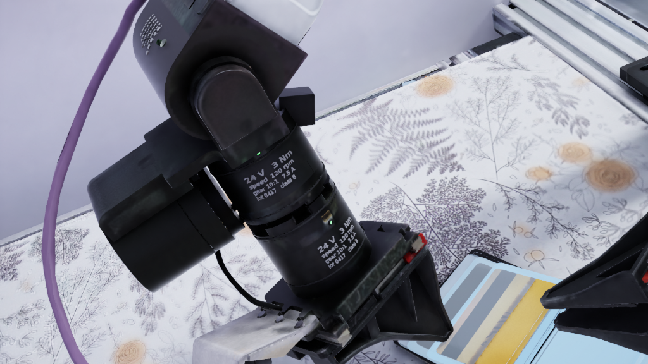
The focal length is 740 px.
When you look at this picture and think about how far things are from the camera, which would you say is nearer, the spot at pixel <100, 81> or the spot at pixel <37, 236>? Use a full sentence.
Of the spot at pixel <100, 81> and the spot at pixel <37, 236>, the lower depth value goes to the spot at pixel <100, 81>.
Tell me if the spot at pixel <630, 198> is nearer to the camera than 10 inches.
No.
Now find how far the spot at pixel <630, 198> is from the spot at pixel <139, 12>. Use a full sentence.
A straight line from the spot at pixel <139, 12> to the spot at pixel <630, 198> would be 18.8 inches long.
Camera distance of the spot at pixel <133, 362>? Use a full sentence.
Judging by eye, the spot at pixel <133, 362> is 22.6 inches from the camera.
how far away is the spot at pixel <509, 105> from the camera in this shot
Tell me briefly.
The spot at pixel <509, 105> sits 27.8 inches from the camera.
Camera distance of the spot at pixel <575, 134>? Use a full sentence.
The distance from the camera to the spot at pixel <575, 134> is 25.7 inches.
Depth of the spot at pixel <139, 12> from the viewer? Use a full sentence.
Relative to the camera, the spot at pixel <139, 12> sits at a depth of 28.4 inches.
